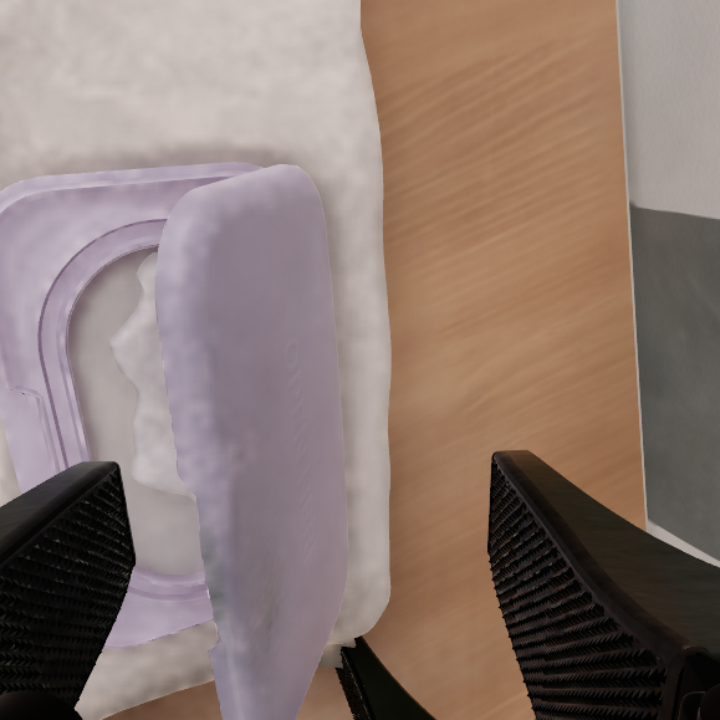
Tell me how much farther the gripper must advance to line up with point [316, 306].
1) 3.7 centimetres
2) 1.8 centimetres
1
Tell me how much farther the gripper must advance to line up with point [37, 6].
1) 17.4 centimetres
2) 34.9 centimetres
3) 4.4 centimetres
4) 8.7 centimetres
3
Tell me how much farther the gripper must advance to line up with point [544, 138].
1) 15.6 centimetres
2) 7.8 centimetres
1
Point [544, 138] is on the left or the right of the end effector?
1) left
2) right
2
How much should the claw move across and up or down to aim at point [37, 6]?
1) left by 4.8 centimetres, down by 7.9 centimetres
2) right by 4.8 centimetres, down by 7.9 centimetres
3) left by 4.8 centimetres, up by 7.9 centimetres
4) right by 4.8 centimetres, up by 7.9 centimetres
3
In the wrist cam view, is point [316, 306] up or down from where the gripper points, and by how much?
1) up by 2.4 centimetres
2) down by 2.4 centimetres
1
